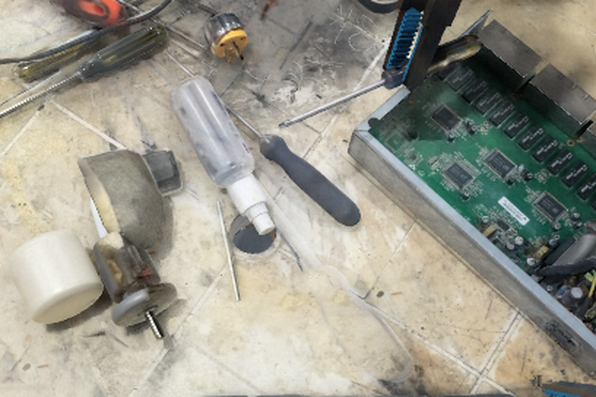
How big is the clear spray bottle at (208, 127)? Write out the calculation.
Physical span ≈ 10.1 cm
Edges: (182, 81), (236, 176)
Span in pixels = √((236 − 182)² + (176 − 81)²) = 109 px
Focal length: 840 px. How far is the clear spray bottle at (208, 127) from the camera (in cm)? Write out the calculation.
Distance = focal length × physical span ÷ span in pixels = 840 × 10.1 ÷ 109 = 77.8 cm
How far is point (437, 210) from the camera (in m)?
0.708
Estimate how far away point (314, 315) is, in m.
0.724
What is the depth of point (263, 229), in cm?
72.5
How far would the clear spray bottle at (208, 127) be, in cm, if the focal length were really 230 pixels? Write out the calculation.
Distance = focal length × physical span ÷ span in pixels = 230 × 10.1 ÷ 109 = 21.3 cm
